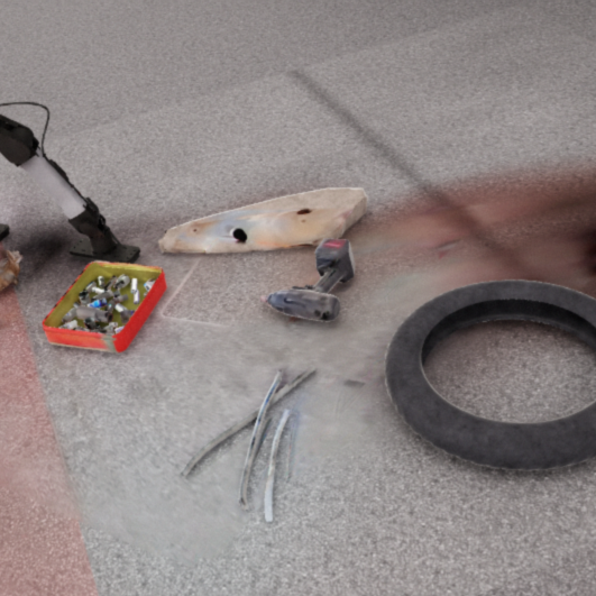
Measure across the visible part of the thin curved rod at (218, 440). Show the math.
Physical size: about 22.9 cm
Edges: (180, 472), (261, 405)
Apparent size = sqrt((261 - 180)^2 + (472 - 405)^2) = 105 px
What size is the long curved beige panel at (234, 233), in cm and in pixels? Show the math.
Physical size: about 57.2 cm
Edges: (160, 248), (366, 207)
Apparent size = sqrt((366 - 160)^2 + (248 - 207)^2) = 210 px
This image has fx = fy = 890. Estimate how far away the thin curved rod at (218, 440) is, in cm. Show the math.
Distance from the camera = focal length * physical size / apparent size = 890 * 22.9 / 105 = 194.1 cm
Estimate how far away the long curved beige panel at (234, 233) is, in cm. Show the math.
Distance from the camera = focal length * physical size / apparent size = 890 * 57.2 / 210 = 242.4 cm
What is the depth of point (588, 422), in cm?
165.0
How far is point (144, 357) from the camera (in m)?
2.108
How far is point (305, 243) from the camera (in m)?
2.364
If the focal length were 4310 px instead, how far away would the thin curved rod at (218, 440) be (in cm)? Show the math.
Distance from the camera = focal length * physical size / apparent size = 4310 * 22.9 / 105 = 940.0 cm
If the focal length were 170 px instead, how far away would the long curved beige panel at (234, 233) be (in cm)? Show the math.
Distance from the camera = focal length * physical size / apparent size = 170 * 57.2 / 210 = 46.3 cm
